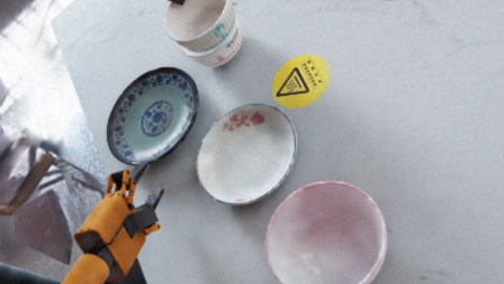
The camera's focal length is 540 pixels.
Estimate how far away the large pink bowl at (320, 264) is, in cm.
67.8
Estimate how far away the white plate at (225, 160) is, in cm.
83.0
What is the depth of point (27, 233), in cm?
146.5
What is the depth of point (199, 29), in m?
0.886
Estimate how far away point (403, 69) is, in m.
0.771
